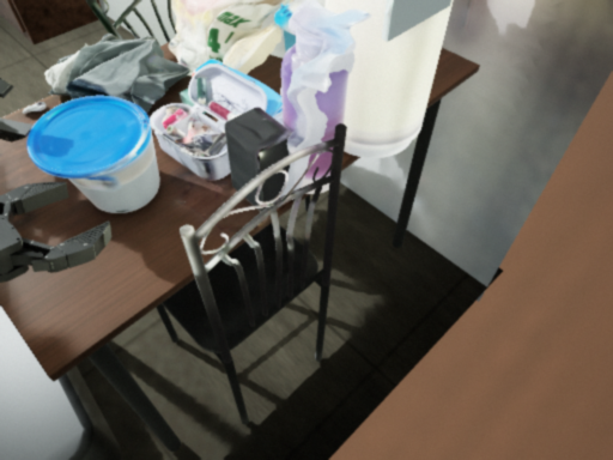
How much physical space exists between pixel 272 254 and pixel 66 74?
0.60 meters

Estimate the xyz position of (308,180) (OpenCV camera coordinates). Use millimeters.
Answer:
(3, -91, 874)

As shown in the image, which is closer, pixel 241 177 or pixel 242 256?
pixel 241 177

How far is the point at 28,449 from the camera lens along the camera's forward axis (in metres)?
1.02

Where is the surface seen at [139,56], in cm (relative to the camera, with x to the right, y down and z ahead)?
(-36.8, -38.1, 104.5)

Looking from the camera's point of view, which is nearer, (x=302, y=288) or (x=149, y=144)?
(x=149, y=144)

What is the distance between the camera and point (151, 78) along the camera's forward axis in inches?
40.85

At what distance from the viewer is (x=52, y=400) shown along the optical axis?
3.561 feet

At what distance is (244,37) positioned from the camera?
3.607 feet

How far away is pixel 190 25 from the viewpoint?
3.693ft

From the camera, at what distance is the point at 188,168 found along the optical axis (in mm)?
944

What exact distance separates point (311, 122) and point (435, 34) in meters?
0.26

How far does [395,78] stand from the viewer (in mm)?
816

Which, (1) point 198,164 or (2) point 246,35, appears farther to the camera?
(2) point 246,35

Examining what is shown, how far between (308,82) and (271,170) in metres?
0.14

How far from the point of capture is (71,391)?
1104mm

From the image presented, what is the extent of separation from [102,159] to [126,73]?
350 mm

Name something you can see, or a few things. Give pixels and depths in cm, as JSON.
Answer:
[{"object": "purple water bottle", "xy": [328, 59], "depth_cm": 66.6}, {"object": "translucent tub", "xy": [126, 186], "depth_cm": 81.4}, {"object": "sewing box", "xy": [232, 82], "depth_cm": 97.4}, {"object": "black metal chair", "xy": [254, 294], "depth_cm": 106.0}]
